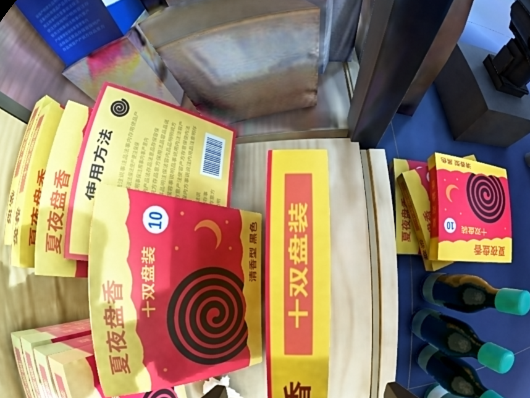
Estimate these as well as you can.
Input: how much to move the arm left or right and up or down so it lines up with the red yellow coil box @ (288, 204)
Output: Move the gripper 0.3in to the left and 3.3in up.
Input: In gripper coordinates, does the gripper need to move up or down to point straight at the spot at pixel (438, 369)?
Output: To aim directly at the spot at pixel (438, 369), the end effector must shift, in its own frame, down.
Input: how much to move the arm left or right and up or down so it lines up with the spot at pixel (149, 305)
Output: Move the gripper 3.8in to the left and 0.8in up.
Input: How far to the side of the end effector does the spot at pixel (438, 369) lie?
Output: For the spot at pixel (438, 369): 6.5in to the right.
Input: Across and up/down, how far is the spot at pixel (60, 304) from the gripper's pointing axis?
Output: To center the spot at pixel (60, 304) on the tool axis, the gripper moves 9.3in to the left and 0.4in down.
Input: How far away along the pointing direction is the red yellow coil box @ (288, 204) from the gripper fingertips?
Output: Roughly 0.3in.
